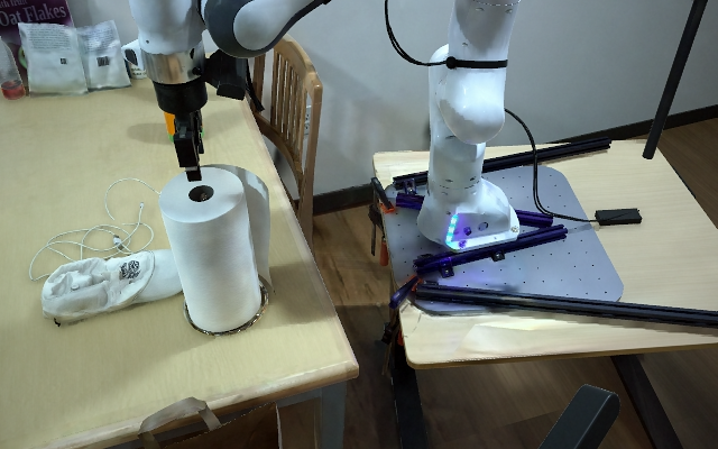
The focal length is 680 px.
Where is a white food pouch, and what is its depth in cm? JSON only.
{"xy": [61, 73], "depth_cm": 188.2}
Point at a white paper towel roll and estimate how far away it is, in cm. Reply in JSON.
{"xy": [230, 202], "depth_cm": 111.1}
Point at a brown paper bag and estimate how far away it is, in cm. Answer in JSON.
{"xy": [267, 418], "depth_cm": 111.1}
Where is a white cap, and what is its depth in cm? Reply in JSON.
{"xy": [75, 290], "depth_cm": 129.5}
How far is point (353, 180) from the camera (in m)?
2.71
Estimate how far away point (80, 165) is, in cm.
167.5
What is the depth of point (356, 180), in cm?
271.5
